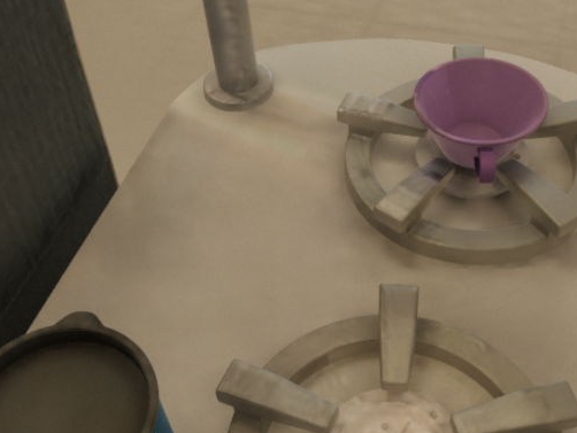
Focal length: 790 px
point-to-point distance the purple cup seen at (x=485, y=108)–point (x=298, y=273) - 13 centimeters.
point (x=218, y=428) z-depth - 32 centimeters.
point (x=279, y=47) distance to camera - 49 centimeters.
